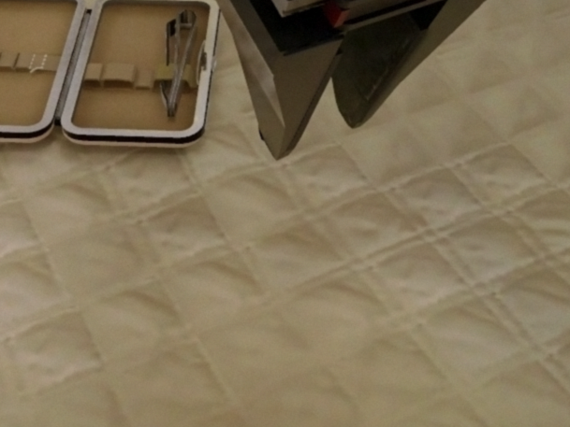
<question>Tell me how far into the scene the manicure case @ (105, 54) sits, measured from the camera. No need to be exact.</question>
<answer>roughly 20 inches</answer>
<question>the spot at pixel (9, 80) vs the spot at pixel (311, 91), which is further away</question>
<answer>the spot at pixel (9, 80)</answer>
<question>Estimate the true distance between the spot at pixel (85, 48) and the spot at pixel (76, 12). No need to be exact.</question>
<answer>roughly 1 inch</answer>
